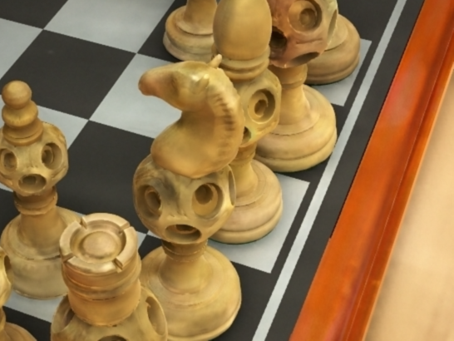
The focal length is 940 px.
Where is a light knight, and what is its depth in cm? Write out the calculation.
Position in the image: (198, 187)
Endpoints: (133, 196), (236, 198)
Size in pixels = sqrt((236 - 133)^2 + (198 - 196)^2) = 103 px
Actual size: about 2.6 cm
Distance from the camera = focal length * actual size / size in pixels = 940 * 2.6 / 103 = 23.7 cm
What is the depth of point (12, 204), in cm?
29.5
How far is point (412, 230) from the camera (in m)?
0.31
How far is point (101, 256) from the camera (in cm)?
18.4
